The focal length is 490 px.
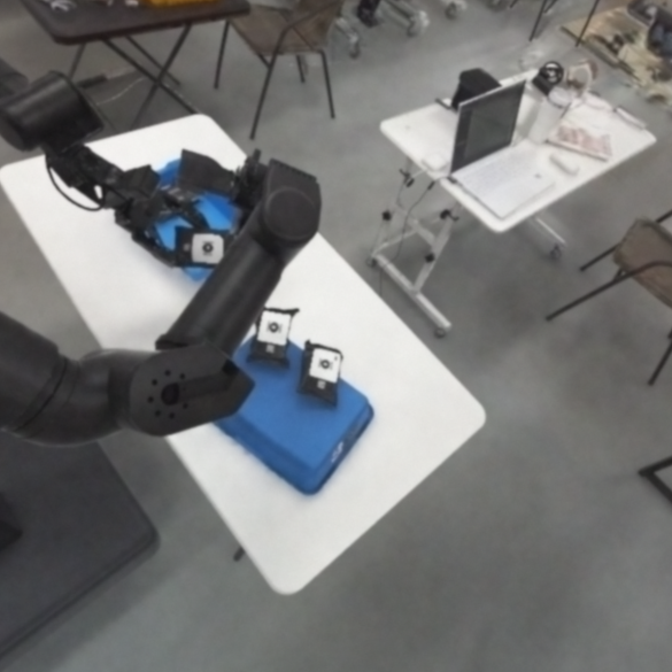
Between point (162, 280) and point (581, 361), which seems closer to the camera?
point (162, 280)

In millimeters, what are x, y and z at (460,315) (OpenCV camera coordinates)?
(579, -97, 2250)

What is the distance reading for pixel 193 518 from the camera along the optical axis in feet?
5.185

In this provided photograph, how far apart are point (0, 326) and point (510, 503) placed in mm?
1818

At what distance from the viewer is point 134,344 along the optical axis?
3.355 feet

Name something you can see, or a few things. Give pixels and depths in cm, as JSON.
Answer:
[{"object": "black packet", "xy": [271, 352], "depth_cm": 95.3}, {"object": "table", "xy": [435, 129], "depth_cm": 175.8}, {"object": "chair", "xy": [648, 253], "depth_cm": 208.1}, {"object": "laptop", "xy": [502, 193], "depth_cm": 161.6}]

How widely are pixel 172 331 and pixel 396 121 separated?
1491 millimetres

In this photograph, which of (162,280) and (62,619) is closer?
(162,280)

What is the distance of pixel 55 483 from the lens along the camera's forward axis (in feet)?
4.366

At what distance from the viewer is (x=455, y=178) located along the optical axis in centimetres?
161.1

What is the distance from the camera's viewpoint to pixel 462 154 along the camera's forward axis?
5.257ft

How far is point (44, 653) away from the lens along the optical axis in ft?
4.383

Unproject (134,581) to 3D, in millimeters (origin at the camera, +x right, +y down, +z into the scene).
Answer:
(-597, 731, 1460)

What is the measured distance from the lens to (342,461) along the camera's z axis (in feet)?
3.203

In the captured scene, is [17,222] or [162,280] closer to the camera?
[162,280]

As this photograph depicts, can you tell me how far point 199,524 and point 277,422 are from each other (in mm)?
868

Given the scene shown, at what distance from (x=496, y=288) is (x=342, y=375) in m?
1.555

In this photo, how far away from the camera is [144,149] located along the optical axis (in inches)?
52.28
